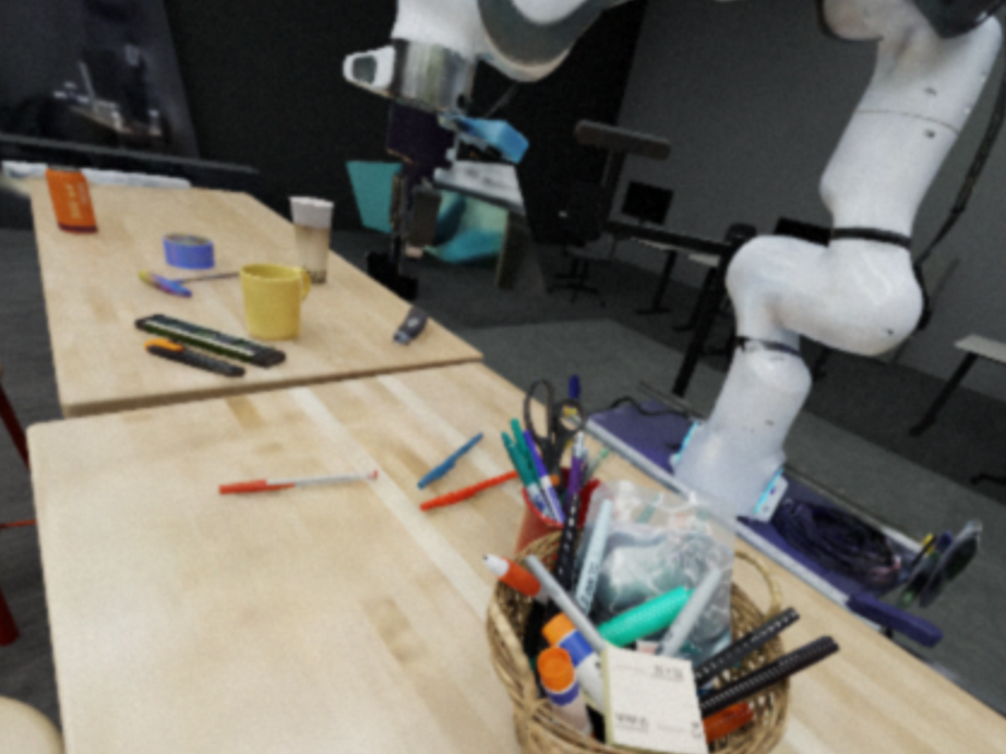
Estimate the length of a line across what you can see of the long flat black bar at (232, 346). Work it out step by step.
Physical span ≈ 22.5 cm
Endpoints: (141, 319), (283, 361)
Span in the image = √((283 - 141)² + (361 - 319)²) = 148 px
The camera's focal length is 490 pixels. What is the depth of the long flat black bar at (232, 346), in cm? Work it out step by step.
Distance from the camera = focal length · physical span / span in the image = 490 · 22.5 / 148 = 74.5 cm
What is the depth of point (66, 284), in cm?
82.3
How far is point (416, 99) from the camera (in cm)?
49.2
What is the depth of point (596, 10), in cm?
41.3
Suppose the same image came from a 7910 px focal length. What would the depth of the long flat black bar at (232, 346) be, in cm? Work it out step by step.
Distance from the camera = focal length · physical span / span in the image = 7910 · 22.5 / 148 = 1202.5 cm
